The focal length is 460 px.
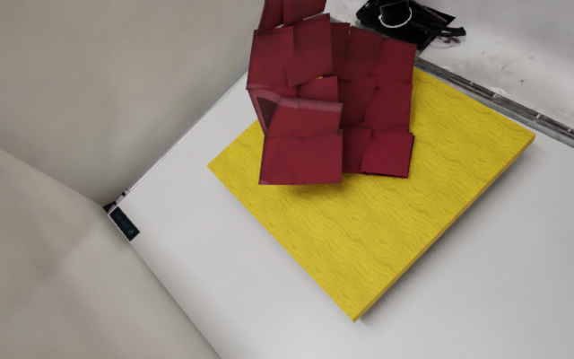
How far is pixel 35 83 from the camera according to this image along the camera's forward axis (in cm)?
86.6

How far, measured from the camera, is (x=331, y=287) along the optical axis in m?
0.741

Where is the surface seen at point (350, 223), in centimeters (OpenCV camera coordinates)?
(10.9, 7.5, 78.3)

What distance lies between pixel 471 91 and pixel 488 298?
1.408 ft

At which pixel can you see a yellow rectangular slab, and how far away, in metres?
(344, 218), 0.791 metres

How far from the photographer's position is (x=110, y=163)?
1081mm

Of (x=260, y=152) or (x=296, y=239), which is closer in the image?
(x=296, y=239)

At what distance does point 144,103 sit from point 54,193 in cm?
28.7

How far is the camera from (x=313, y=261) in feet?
2.532

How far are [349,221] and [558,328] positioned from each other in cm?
35.3

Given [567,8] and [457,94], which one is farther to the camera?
[567,8]

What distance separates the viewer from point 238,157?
36.64 inches

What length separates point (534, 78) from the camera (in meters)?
0.885

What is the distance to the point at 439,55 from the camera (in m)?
0.991

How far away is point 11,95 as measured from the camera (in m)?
0.848

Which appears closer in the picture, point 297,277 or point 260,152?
point 297,277

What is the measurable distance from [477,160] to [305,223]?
311 mm

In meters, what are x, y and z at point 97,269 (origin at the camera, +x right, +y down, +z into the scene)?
(-0.305, 0.145, 0.733)
